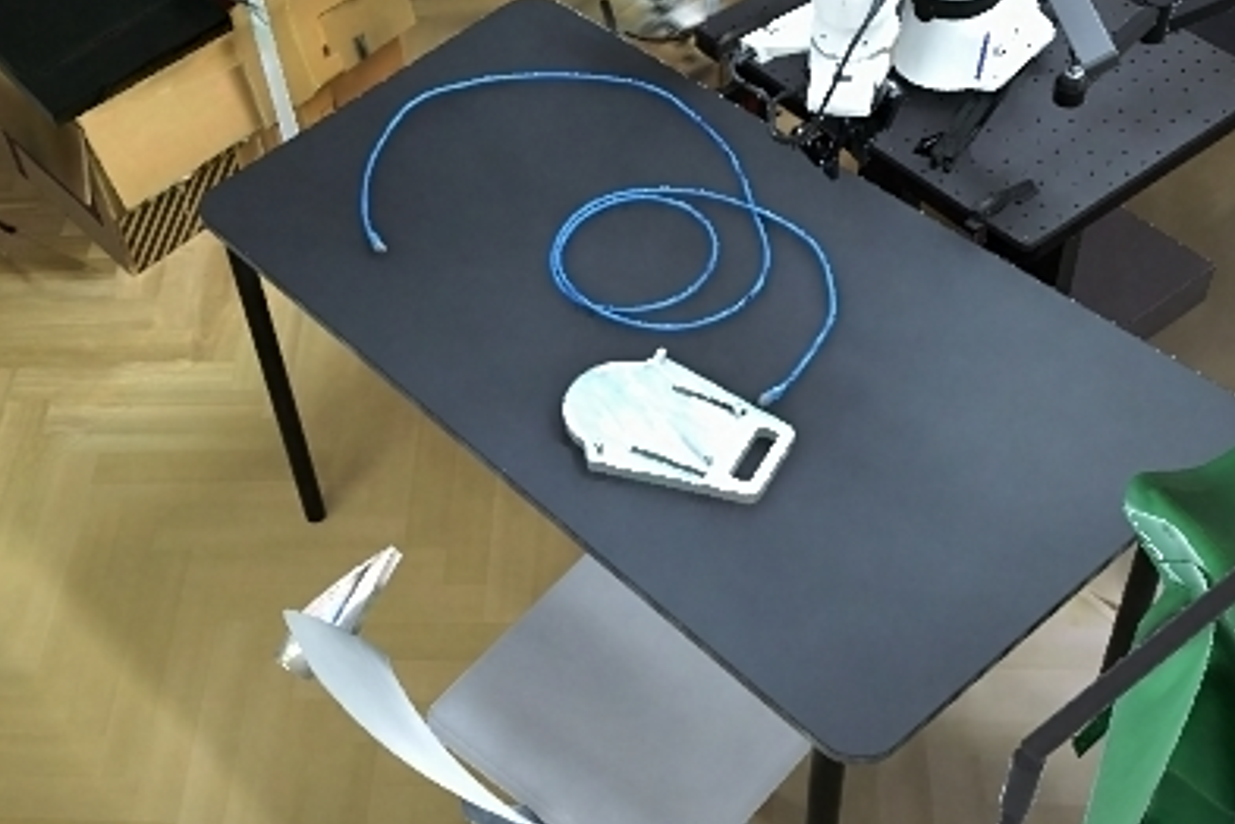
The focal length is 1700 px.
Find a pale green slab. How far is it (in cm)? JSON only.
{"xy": [604, 419], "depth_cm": 211.2}
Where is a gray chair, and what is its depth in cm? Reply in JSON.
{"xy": [648, 712], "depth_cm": 221.1}
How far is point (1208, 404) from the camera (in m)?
2.005
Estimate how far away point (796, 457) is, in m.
2.054
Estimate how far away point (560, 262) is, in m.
2.333
